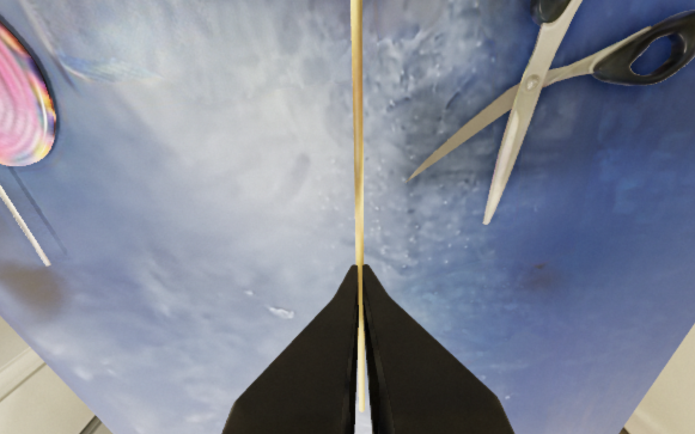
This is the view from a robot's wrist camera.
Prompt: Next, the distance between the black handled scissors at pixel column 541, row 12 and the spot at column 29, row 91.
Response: approx. 394 mm

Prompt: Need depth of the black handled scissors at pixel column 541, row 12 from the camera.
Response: approx. 156 mm

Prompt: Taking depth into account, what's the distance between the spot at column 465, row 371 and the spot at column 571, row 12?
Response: approx. 246 mm

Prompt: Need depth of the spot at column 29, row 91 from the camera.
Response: approx. 199 mm

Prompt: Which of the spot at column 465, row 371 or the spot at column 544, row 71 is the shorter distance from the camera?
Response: the spot at column 465, row 371

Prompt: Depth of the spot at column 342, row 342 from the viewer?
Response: approx. 56 mm

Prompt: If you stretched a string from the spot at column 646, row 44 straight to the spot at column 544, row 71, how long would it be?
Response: approx. 68 mm

